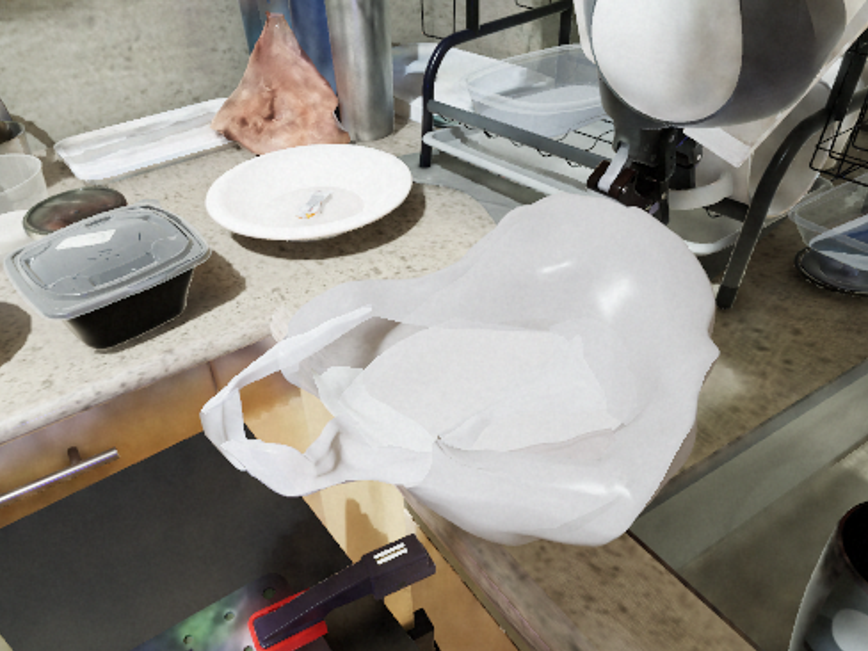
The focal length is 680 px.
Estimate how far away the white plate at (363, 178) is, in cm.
75.4
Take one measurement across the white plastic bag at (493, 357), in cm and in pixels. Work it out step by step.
Physical size ≈ 26.1 cm
Opposite edges: (295, 313), (697, 403)
Size in pixels = √((697 - 295)² + (403 - 313)²) = 412 px
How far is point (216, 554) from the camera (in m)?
0.44
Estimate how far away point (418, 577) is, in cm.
39.2
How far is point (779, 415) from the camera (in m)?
0.49
